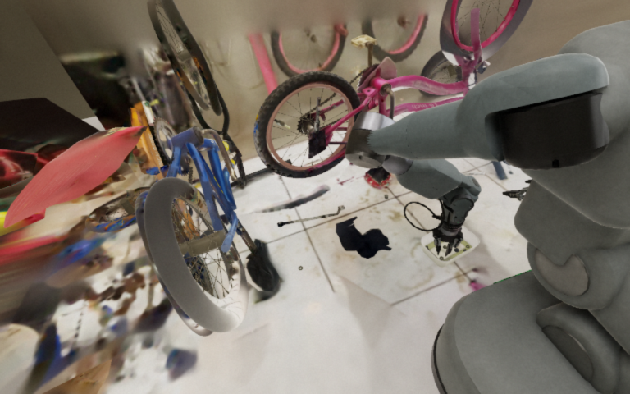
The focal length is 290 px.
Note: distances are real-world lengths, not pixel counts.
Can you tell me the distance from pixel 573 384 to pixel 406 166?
50.9cm

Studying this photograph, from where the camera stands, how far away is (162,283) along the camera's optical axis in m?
0.718

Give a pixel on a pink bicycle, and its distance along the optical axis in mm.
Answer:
[376, 88], 1101 mm

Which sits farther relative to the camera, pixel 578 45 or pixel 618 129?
pixel 578 45

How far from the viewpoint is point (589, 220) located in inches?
17.56

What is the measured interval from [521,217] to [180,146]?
2.741ft

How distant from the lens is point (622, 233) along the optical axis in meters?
0.439

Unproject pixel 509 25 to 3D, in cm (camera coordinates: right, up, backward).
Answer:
(78.9, 69.5, -119.4)

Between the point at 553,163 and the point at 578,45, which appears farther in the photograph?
the point at 578,45

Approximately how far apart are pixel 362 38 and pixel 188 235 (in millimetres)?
963

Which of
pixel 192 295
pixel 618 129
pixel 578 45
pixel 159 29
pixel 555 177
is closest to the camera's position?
pixel 618 129

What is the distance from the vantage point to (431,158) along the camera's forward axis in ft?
1.623

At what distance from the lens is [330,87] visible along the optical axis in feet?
3.328

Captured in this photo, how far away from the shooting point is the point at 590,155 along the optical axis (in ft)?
1.042

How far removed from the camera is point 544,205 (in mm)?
515

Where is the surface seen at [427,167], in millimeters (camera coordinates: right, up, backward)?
(267, 71, -694)

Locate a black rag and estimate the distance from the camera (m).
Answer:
(376, 244), 1.133 m

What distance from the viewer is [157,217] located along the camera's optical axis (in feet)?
1.699

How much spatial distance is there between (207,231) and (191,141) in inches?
10.16
